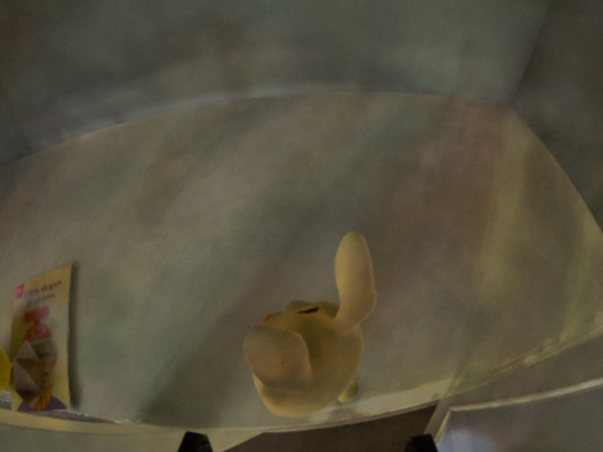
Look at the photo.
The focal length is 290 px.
Is the yellow bunny figurine near 299,357 less than 10 cm out from the lens? Return a boolean.
=> True
Need the farther of the spot at pixel 108,407 and the spot at pixel 309,211 from the camera.
=> spot at pixel 309,211
farther from camera: the small brown faceted ornament near 24,357 or the spot at pixel 480,0?
=> spot at pixel 480,0
Report the point-to-point distance between the yellow bunny figurine near 299,357 and the colourful paper near 48,339. (in cm) Leave out the unit.
=> 26.9
Estimate depth: the colourful paper near 48,339. (in cm) Leave out the unit.
=> 18.6
